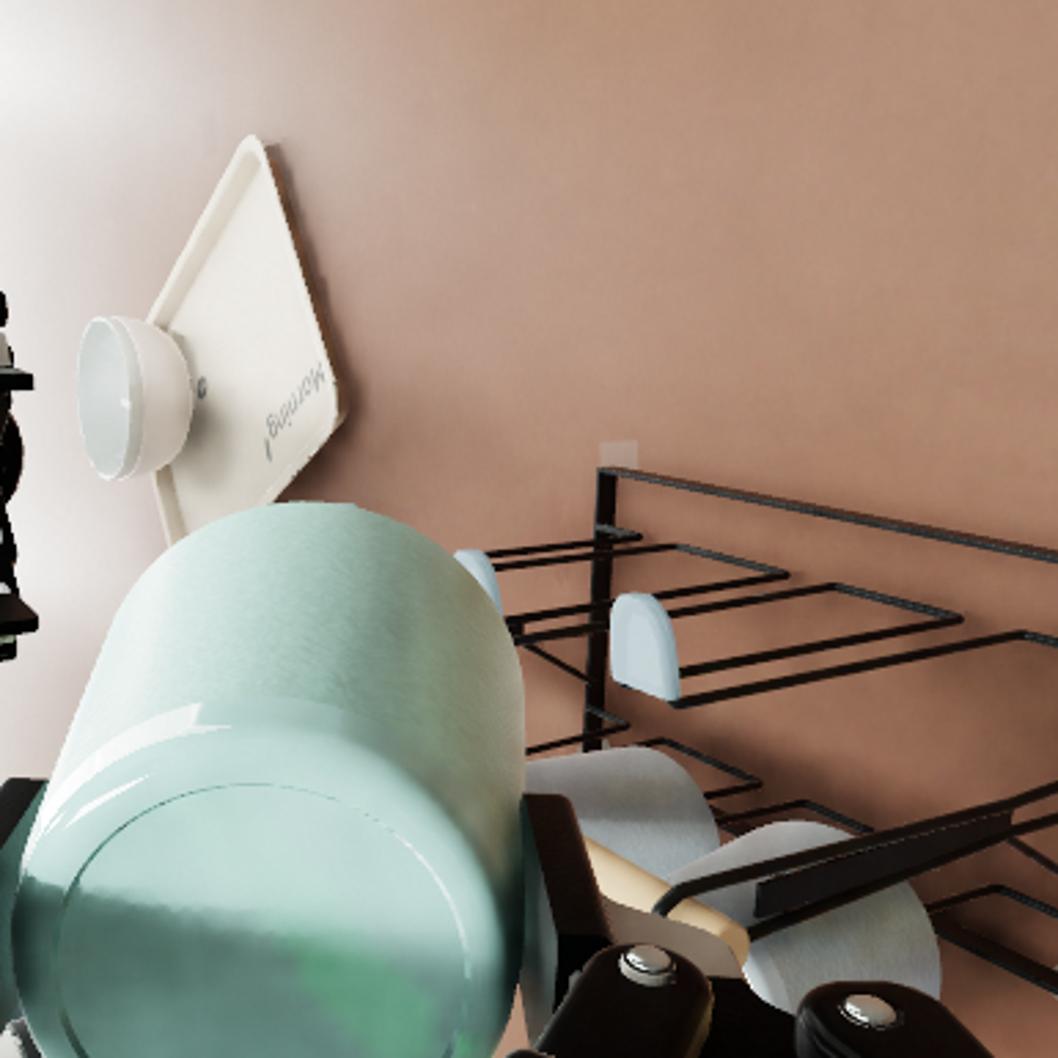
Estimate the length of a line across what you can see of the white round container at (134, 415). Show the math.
Real size ≈ 11.5 cm
Endpoints: (134, 319), (134, 478)
Apparent size = 478 − 319 = 159 px
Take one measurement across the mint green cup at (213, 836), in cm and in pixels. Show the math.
Real size ≈ 5.6 cm
Endpoints: (30, 836), (522, 836)
Apparent size = 522 − 30 = 492 px
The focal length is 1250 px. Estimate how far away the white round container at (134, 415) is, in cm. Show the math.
Depth = focal length × real size / apparent size = 1250 × 11.5 / 159 = 90.4 cm
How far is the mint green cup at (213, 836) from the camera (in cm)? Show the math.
Depth = focal length × real size / apparent size = 1250 × 5.6 / 492 = 14.2 cm
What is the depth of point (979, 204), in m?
0.39
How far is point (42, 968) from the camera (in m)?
0.14
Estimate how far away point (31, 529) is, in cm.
136.6
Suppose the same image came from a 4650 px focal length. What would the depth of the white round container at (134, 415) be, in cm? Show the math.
Depth = focal length × real size / apparent size = 4650 × 11.5 / 159 = 336.3 cm
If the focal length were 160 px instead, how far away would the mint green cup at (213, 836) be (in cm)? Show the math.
Depth = focal length × real size / apparent size = 160 × 5.6 / 492 = 1.8 cm
